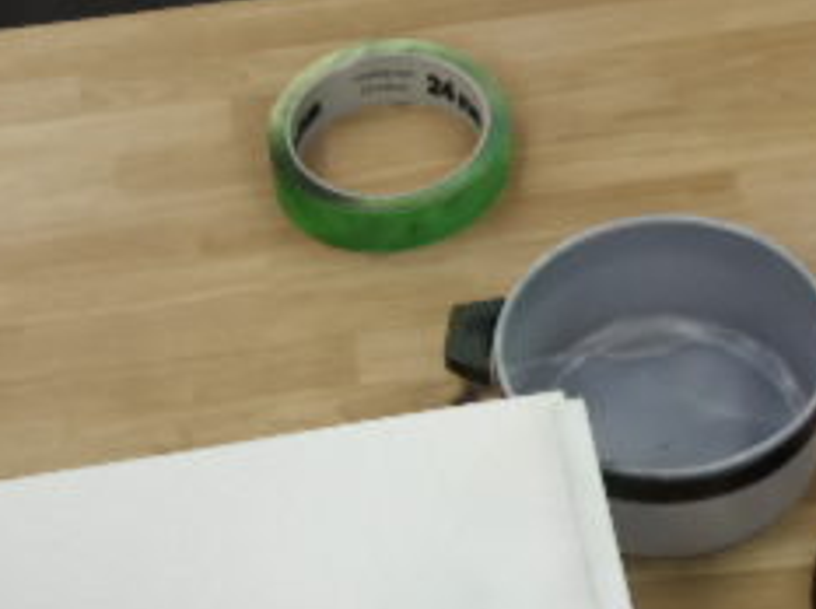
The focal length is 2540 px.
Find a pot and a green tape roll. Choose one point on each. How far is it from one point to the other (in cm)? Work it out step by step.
Pot: pixel (691, 407), depth ~ 98.3 cm
Green tape roll: pixel (355, 218), depth ~ 104.8 cm
Offset in the image plane ~ 14.8 cm
Depth offset = 104.8 - 98.3 = 6.5 cm
Total distance = sqrt(offset in the image plane**2 + depth offset**2) = sqrt(14.8**2 + 6.5**2) = 16.2 cm
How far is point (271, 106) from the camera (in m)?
1.121
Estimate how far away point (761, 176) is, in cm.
105.0
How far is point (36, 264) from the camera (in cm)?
108.9
